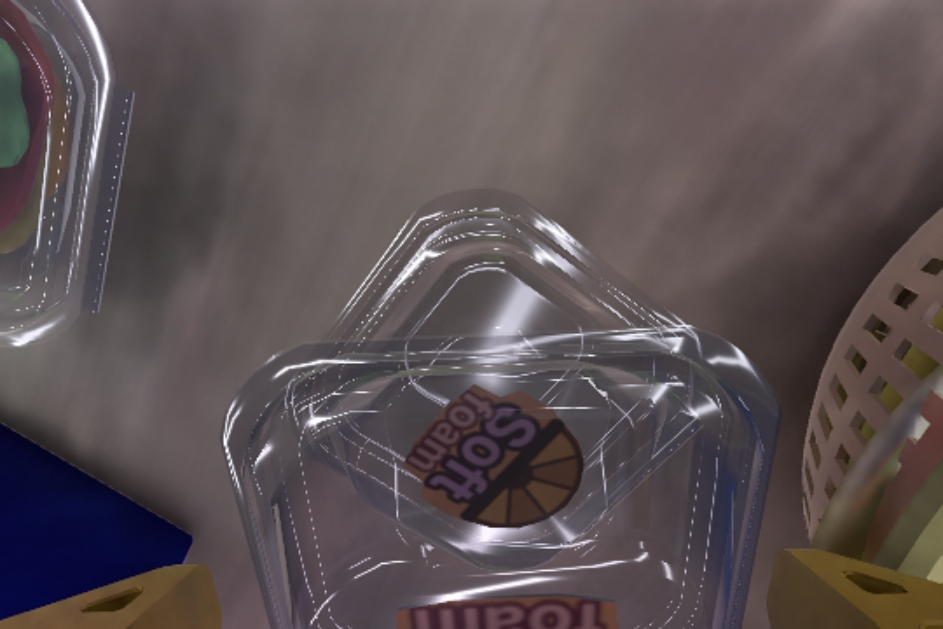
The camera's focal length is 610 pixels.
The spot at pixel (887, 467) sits 7.4 centimetres from the gripper's fingertips.
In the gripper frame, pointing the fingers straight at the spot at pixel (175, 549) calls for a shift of 9.0 centimetres left and 6.1 centimetres down.
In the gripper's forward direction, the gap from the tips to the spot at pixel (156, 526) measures 7.0 centimetres.
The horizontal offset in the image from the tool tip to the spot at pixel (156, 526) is 9.6 centimetres left.
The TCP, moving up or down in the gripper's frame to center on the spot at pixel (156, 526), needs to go 5.5 centimetres down.
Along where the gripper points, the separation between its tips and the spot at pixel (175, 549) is 6.7 centimetres.
